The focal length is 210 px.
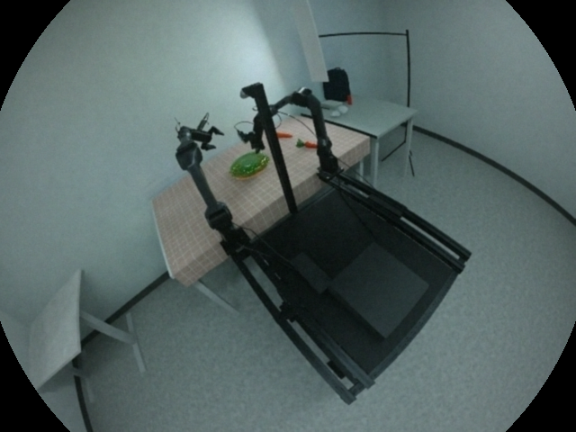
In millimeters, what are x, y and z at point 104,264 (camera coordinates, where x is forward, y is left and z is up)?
(1262, 1526, -401)

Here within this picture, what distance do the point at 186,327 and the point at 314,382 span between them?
105.6 cm

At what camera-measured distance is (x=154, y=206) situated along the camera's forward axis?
126.3 centimetres

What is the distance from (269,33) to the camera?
47.14 inches

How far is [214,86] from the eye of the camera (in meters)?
1.227

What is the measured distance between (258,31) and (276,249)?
1549 millimetres

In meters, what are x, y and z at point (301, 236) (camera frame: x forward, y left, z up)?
(0.887, -0.055, -0.085)

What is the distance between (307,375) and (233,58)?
2.165 m

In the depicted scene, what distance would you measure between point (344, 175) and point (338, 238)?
0.375 metres

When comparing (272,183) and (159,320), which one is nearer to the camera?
(272,183)

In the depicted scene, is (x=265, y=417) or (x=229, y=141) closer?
(x=265, y=417)

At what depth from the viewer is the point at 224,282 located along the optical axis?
1.627m

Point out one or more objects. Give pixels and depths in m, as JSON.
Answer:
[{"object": "black box", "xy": [368, 287], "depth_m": 0.604}, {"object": "black backpack", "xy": [341, 91], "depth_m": 1.665}]

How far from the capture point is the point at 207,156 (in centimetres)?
148.1

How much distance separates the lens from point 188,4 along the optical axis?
0.755 metres

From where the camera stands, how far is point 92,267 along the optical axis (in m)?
1.185

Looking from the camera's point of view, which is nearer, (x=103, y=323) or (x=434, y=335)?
(x=434, y=335)

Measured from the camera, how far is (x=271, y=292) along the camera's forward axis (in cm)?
148.7
